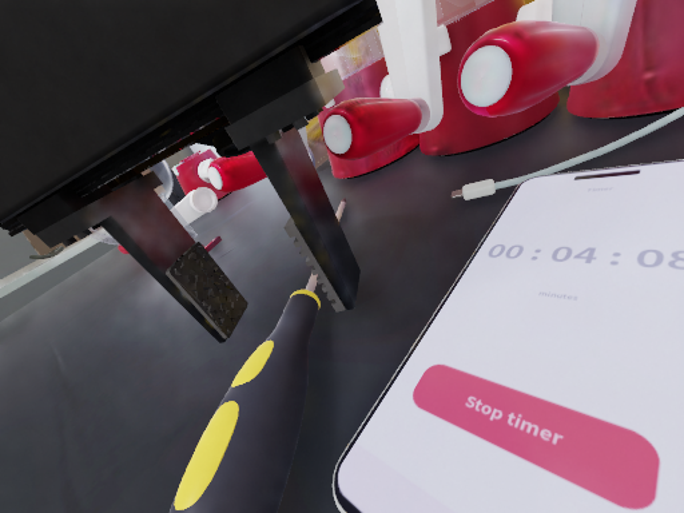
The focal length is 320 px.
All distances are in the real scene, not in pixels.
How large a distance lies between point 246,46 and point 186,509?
4.08 inches

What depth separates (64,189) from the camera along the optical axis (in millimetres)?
101

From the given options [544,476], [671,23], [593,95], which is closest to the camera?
[544,476]

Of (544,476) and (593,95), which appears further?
(593,95)

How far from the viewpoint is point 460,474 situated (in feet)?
0.240

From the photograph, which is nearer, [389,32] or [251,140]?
[251,140]

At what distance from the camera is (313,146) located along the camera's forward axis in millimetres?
413

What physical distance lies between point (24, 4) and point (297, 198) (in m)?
0.069

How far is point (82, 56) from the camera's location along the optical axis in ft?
0.231

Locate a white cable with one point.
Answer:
(478,186)

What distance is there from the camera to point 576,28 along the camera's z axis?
0.362ft

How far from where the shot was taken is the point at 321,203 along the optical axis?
108mm

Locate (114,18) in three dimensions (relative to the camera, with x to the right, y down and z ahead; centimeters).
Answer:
(-4.7, -4.9, 6.5)

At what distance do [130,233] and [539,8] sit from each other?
0.879 feet

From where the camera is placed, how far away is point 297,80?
0.070 m

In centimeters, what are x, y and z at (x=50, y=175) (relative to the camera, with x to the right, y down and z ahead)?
(-8.2, -2.3, 9.0)

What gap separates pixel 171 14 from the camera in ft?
0.209

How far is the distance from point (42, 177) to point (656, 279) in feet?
0.580
